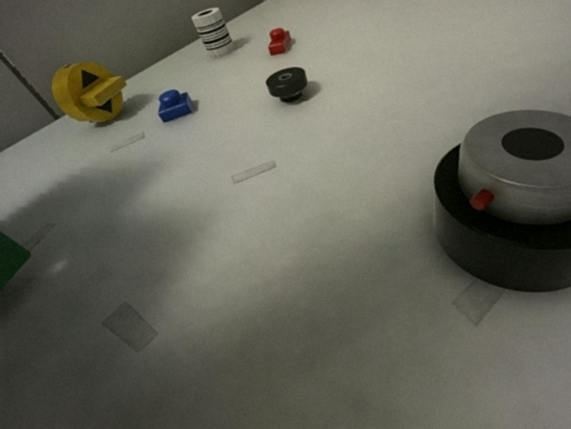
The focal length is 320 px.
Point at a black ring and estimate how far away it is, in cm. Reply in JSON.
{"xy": [538, 219], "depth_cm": 10.3}
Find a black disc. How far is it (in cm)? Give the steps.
Location: (287, 84)
Endpoints: (268, 92), (307, 79)
Span in the image = √((307 - 268)² + (92 - 79)²) = 41 px
True span ≈ 3.2 cm
Depth = focal length · true span / span in the image = 320 · 3.2 / 41 = 25.0 cm
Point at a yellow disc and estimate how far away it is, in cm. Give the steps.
Location: (90, 86)
Endpoints: (80, 121), (94, 62)
Span in the image = √((94 - 80)² + (121 - 62)²) = 61 px
True span ≈ 5.8 cm
Depth = focal length · true span / span in the image = 320 · 5.8 / 61 = 30.4 cm
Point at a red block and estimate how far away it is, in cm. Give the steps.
Location: (282, 43)
Endpoints: (278, 54), (281, 28)
Span in the image = √((281 - 278)² + (54 - 28)²) = 26 px
True span ≈ 2.8 cm
Depth = focal length · true span / span in the image = 320 · 2.8 / 26 = 34.5 cm
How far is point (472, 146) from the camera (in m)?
0.114
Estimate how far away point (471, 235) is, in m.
0.111
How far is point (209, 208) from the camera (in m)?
0.193
